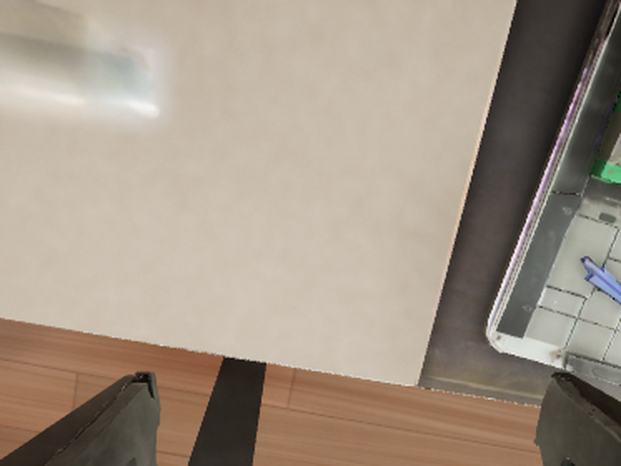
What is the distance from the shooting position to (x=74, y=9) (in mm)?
286

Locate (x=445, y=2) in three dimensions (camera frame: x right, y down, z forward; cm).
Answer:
(6.9, -11.8, 28.5)

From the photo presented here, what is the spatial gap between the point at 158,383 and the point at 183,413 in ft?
0.277

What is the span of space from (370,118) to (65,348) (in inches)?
41.01

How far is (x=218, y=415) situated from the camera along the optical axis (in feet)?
1.860

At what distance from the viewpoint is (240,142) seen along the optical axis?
0.979 feet

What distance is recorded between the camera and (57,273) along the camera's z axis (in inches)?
12.29

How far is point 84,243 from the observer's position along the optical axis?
0.309 metres

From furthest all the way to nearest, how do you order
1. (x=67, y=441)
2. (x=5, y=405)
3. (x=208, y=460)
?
(x=5, y=405), (x=208, y=460), (x=67, y=441)

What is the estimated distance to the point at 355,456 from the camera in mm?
1194

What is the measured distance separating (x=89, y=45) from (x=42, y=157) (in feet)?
0.212

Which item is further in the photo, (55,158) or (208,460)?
(208,460)

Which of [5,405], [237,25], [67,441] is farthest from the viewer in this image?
[5,405]

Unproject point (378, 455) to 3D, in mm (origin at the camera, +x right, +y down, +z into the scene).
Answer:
(148, 483, 1194)

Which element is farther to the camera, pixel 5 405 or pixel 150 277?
pixel 5 405

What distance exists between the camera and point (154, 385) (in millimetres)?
96

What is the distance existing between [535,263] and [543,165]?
0.058m

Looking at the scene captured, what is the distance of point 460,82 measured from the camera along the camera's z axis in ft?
0.963

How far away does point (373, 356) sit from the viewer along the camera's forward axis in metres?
0.325

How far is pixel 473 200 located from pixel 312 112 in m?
0.111

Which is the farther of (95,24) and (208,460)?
(208,460)

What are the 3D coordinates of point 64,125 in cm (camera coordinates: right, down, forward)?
(-13.2, -5.8, 29.6)

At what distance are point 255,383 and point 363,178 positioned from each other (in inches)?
16.44
